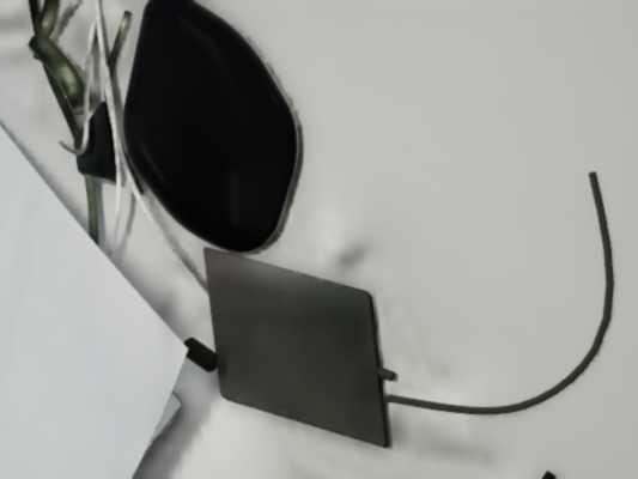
> Is the camera more than 60 cm away from the black mouse seen at (x=194, y=152)?
yes
> Say the depth of the spot at (x=108, y=28). (Unit: cm) Tell me briefly.
The depth is 107.9 cm.
> Depth reading at the portable drive seen at (x=277, y=326), in cm? Tell me briefly.
The camera is 95.1 cm from the portable drive seen at (x=277, y=326).
> Quick one: depth of the spot at (x=423, y=4), in cm? Tell me briefly.
99.7 cm or so.
> camera to the spot at (x=241, y=381) distance pls
(Unit: cm) Tell me briefly.
94.8 cm from the camera.
> Quick one: depth of the spot at (x=272, y=401), in cm? Tell me briefly.
Depth: 93.6 cm.
